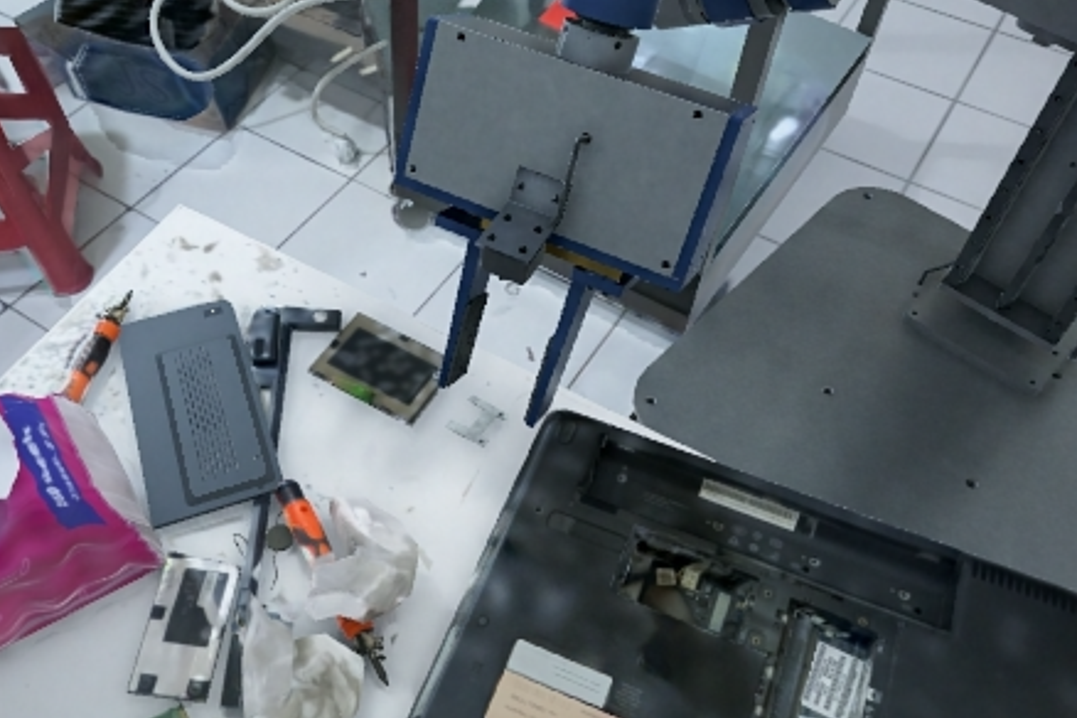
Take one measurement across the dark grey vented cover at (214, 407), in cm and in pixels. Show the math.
Actual size ≈ 7.7 cm
Opposite edges: (134, 427), (260, 396)
Apparent size = sqrt((260 - 134)^2 + (427 - 396)^2) = 130 px
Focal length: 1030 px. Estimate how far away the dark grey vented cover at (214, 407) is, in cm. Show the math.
Distance from the camera = focal length * actual size / apparent size = 1030 * 7.7 / 130 = 61.0 cm
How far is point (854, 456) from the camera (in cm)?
113.2
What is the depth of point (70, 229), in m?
1.815
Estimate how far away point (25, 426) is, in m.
0.523
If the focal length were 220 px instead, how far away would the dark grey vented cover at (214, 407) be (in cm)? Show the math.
Distance from the camera = focal length * actual size / apparent size = 220 * 7.7 / 130 = 13.0 cm
